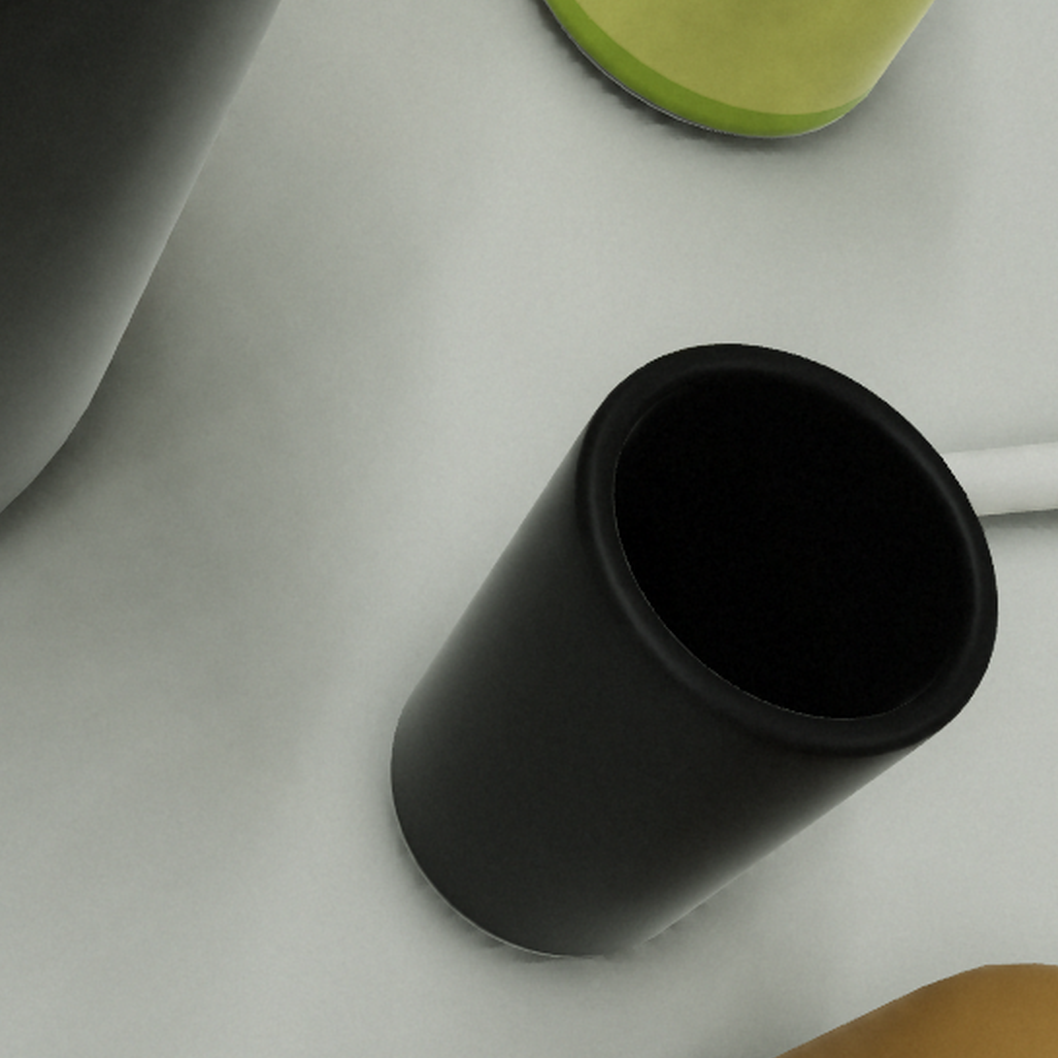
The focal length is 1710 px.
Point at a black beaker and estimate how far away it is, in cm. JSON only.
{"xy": [703, 730], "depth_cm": 9.9}
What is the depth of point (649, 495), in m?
0.121
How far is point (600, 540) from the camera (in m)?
0.099
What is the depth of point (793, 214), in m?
0.179
